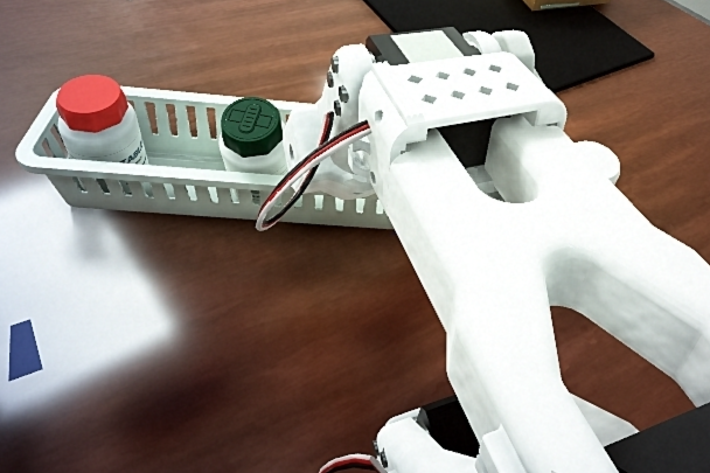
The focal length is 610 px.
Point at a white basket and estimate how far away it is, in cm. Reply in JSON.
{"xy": [176, 173], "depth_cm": 37.5}
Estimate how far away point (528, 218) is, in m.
0.137
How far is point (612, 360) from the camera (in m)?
0.388
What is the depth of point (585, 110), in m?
0.568
